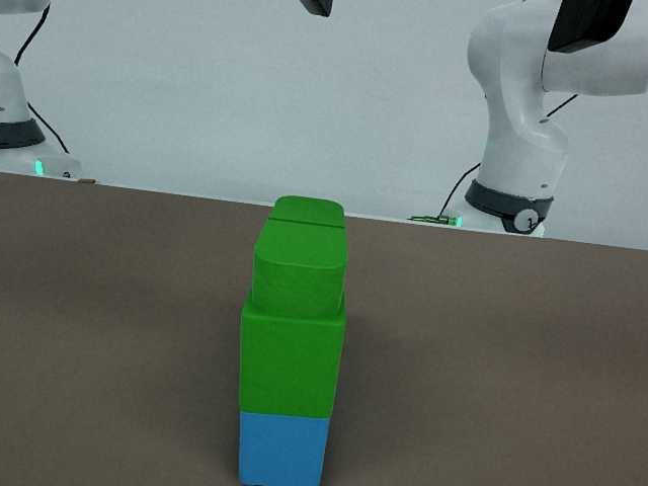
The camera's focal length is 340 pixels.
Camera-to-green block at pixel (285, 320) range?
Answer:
93 millimeters
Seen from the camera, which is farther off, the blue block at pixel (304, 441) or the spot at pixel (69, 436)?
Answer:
the spot at pixel (69, 436)
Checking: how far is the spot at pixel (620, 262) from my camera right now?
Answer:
358 millimeters
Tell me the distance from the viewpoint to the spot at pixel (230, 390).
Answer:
162 millimeters
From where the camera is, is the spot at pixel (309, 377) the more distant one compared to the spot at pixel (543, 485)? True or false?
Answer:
false
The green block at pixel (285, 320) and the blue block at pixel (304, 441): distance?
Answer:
51 millimeters
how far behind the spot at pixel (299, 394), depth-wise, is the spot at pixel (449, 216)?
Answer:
505 millimeters
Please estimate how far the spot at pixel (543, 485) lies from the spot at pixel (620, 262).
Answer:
332 millimeters
